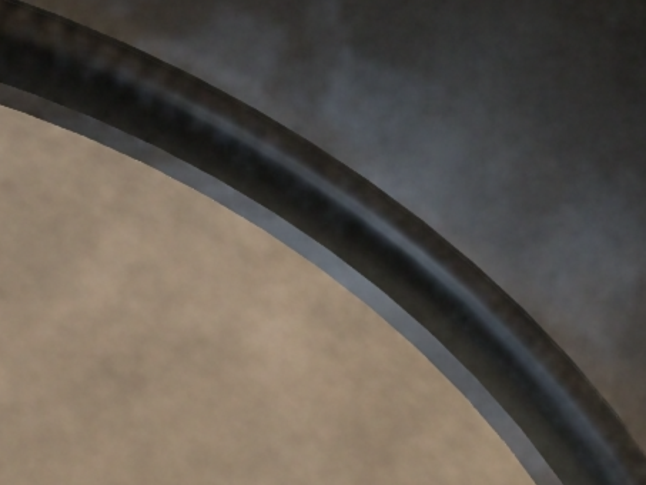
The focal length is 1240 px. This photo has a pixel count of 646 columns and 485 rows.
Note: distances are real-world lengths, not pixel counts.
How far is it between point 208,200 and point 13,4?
1069 mm

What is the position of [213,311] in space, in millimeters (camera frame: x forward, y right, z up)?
(1100, -96, -61)

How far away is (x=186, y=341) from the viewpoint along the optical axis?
1075 mm

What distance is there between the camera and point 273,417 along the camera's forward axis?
3.436ft

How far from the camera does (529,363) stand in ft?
0.355

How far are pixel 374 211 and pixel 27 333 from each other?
0.969m

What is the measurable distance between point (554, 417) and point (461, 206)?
2.0 cm

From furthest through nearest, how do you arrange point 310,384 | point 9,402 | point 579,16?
point 310,384
point 9,402
point 579,16

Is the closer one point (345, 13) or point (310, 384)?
point (345, 13)

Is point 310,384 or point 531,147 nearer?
point 531,147

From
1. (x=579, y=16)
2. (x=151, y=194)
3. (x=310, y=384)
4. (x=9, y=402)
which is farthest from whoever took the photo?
(x=151, y=194)

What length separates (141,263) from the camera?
111.6 centimetres

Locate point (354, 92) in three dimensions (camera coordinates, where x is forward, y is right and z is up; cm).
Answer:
(11.0, 0.3, 1.3)

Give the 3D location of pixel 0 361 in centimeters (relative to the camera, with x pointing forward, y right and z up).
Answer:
(102.8, -26.2, -9.7)

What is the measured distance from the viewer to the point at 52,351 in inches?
41.05

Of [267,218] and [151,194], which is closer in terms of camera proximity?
[267,218]

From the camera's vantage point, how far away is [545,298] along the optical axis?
0.340ft

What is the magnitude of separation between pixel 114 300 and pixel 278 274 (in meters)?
0.151

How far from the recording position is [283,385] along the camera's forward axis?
3.505 ft

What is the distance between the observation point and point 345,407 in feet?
3.504

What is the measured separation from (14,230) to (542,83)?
3.437 feet

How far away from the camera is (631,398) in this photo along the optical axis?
96mm
